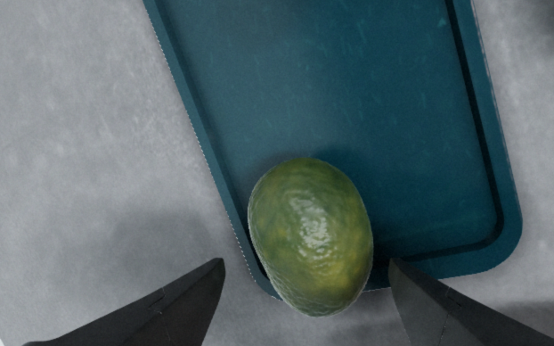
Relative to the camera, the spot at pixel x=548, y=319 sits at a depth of 16 cm.
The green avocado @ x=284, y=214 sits 14 cm from the camera.
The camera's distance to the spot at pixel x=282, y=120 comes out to 20 cm.
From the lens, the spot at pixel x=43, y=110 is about 29 cm away.
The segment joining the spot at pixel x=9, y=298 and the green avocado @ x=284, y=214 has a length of 39 cm.
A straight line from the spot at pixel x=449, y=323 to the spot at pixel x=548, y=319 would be 13 cm long.
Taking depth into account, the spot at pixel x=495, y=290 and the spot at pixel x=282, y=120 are 16 cm apart.
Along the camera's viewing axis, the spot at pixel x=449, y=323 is 9 cm out.
